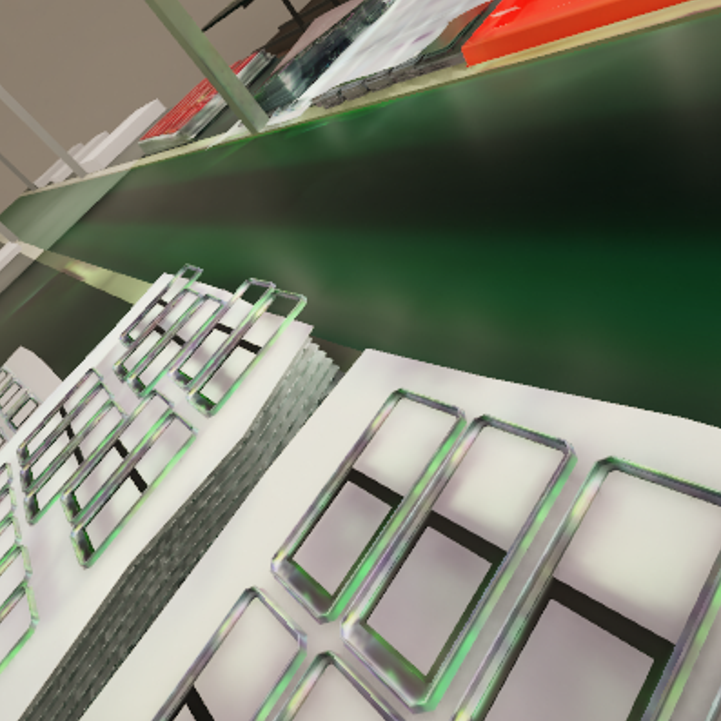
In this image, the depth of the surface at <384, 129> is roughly thirty-two inches.
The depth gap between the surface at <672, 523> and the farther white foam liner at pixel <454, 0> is twenty-six inches.
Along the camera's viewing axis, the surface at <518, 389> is twelve inches out.
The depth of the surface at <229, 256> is thirty-three inches.
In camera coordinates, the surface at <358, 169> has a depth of thirty inches.
